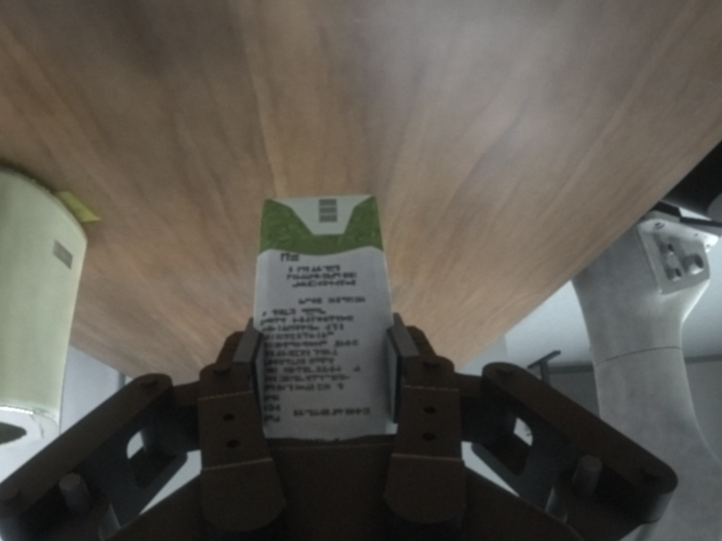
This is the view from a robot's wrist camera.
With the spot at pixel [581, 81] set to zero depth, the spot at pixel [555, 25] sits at -29 mm.
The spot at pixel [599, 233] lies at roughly 338 mm from the camera.
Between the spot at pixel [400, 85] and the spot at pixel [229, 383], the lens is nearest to the spot at pixel [229, 383].
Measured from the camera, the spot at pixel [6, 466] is 453 mm away.
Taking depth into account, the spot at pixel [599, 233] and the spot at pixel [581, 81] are 176 mm apart.
